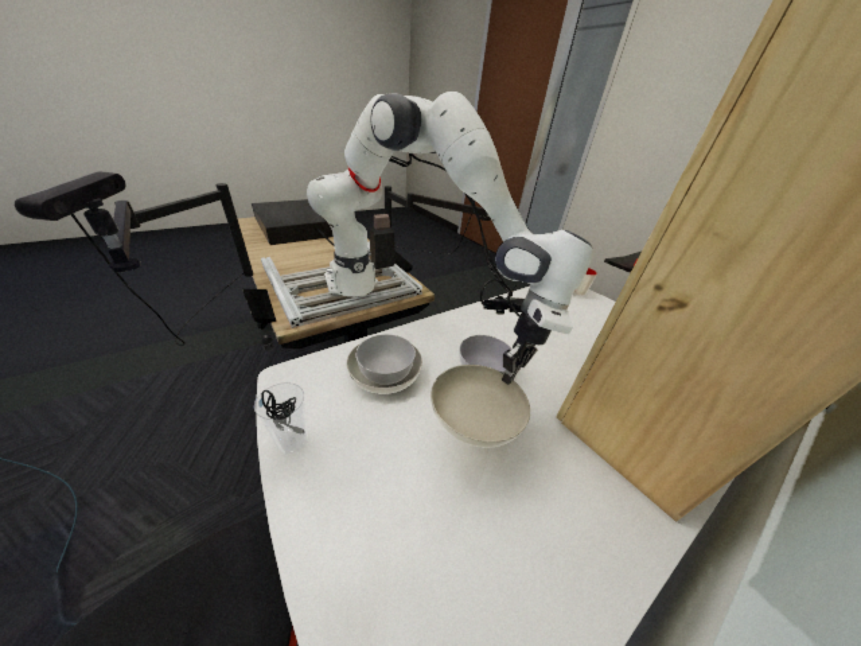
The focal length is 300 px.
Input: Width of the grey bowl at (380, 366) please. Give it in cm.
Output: 16.7
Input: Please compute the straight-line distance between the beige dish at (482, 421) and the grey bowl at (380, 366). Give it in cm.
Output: 37.4
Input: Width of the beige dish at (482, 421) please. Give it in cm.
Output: 21.5
